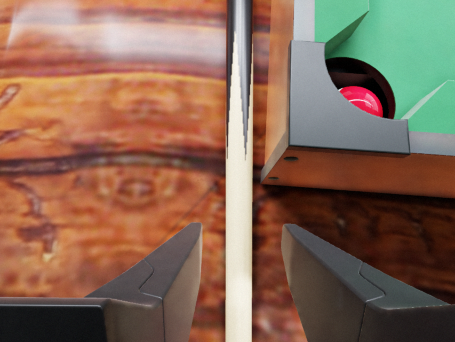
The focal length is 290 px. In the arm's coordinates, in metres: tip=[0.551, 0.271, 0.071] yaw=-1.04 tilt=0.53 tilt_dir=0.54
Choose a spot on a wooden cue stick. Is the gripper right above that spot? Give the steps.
Wooden cue stick: pixel (236, 41)
Spot straight below the gripper: (235, 237)
Gap right in the picture ≈ 0.000 m
Gap up in the picture ≈ 0.108 m
Picture right, in the arm's axes = (cos(yaw), sin(yaw)) = (cos(-1.04), sin(-1.04)) = (0.506, -0.862)
Picture up, in the arm's axes = (-sin(yaw), cos(yaw)) = (0.862, 0.506)
Move = gap right × picture right + gap up × picture up = 0.000 × (0.506, -0.862) + 0.108 × (0.862, 0.506) = (0.093, 0.055) m
Target = tip + move = (0.551, 0.271) + (0.093, 0.055) = (0.644, 0.326) m
Distance to move = √(0.093² + 0.055²) = 0.108 m
Lined up (within 0.02 m)? 0.108 ≥ 0.02, so no
